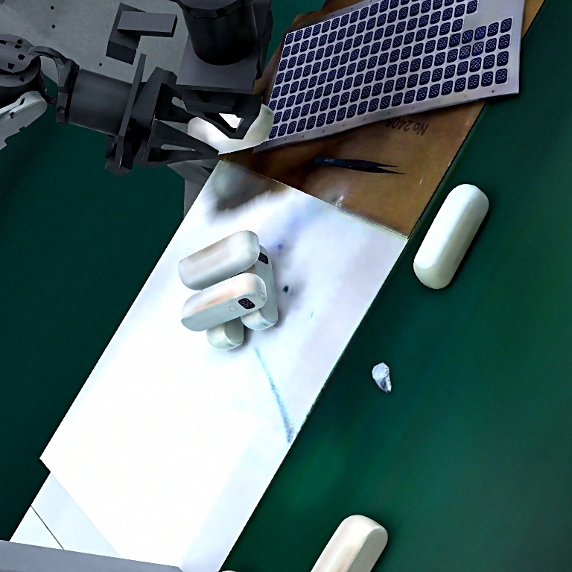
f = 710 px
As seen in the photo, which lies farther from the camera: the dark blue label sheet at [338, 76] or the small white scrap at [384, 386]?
The dark blue label sheet

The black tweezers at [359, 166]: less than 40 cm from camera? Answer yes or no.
No

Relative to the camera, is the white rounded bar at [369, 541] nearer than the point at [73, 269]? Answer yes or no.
Yes

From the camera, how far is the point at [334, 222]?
81.9 cm

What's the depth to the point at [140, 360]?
92.0 cm

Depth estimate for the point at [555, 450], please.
58.0 cm

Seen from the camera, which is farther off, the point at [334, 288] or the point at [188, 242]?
The point at [188, 242]

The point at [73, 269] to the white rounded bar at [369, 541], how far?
210.0 cm

